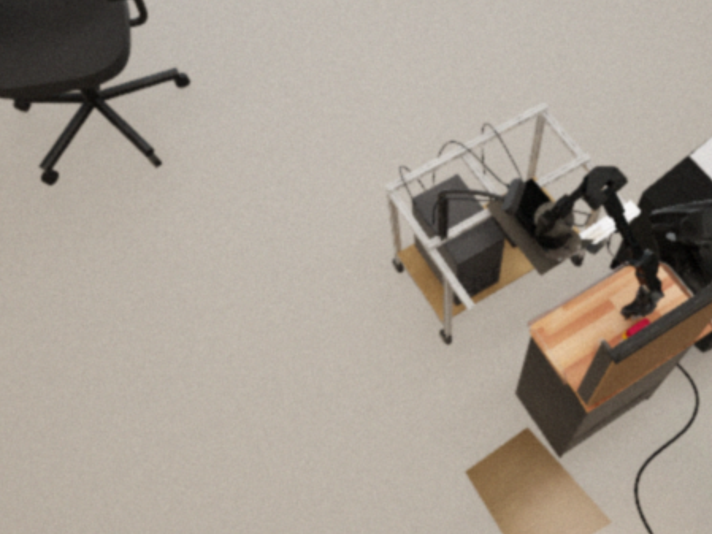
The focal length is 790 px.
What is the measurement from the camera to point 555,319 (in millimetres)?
1969

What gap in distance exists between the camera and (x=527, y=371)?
2185 mm

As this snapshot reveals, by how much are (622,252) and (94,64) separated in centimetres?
177.3

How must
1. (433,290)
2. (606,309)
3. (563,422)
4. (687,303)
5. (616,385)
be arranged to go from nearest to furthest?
(687,303) → (616,385) → (606,309) → (563,422) → (433,290)

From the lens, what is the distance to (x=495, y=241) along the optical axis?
2154 millimetres

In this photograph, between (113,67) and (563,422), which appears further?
(113,67)

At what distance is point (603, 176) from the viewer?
1.665m

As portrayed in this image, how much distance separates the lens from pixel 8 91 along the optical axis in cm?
255.1

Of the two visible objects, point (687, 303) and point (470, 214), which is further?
point (470, 214)

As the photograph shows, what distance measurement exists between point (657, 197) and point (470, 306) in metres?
0.645

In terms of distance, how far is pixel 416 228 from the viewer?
7.010 ft

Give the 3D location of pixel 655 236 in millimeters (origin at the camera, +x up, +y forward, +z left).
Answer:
(84, 2164, -850)

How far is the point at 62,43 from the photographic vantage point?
260.2 cm

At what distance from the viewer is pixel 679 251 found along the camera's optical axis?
211.0cm

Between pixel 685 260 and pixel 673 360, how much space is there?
298 mm

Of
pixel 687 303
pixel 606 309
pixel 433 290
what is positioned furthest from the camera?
pixel 433 290

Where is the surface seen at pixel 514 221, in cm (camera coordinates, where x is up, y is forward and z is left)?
(12.2, 207.5, -42.3)

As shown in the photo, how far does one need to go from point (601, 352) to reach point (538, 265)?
0.455 metres

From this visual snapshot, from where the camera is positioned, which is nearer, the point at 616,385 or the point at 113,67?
the point at 616,385

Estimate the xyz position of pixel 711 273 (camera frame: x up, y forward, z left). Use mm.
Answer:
(-20, 2040, -956)

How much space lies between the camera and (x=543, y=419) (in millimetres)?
2288

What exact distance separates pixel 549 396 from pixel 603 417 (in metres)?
0.172

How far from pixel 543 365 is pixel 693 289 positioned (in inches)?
21.50
